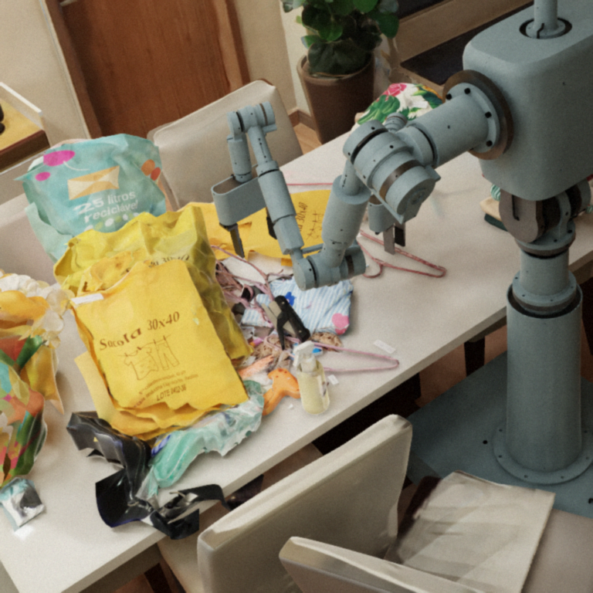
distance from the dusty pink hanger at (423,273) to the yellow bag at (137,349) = 0.74 meters
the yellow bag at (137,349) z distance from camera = 2.04 meters
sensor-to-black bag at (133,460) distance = 1.94 meters
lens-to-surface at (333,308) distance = 2.27 meters
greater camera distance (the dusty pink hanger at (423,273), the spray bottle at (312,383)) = the dusty pink hanger
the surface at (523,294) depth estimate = 2.11 meters
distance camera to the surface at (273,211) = 1.99 meters
